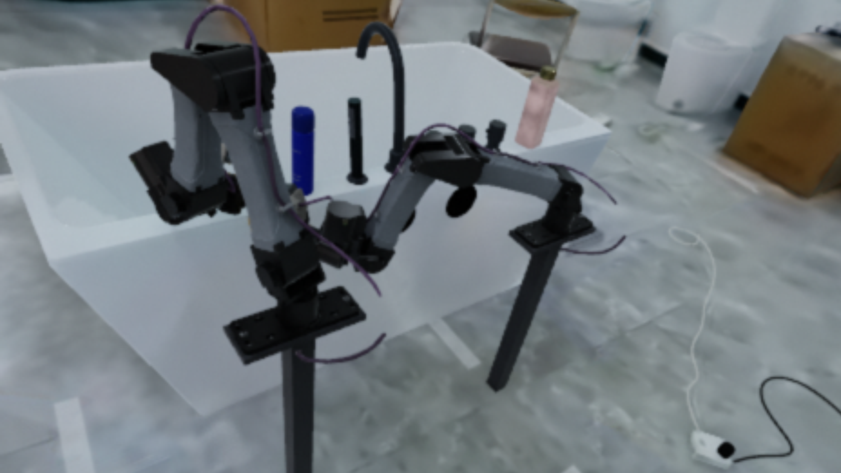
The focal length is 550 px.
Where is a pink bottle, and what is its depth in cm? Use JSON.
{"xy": [542, 104], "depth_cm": 143.8}
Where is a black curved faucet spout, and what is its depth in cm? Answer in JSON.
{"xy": [392, 165], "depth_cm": 128.4}
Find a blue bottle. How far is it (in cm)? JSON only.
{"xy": [305, 171], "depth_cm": 112.2}
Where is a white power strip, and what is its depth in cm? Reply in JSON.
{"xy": [718, 453], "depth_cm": 154.8}
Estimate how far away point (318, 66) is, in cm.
175.2
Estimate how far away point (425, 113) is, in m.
2.085
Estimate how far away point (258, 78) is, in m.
0.684
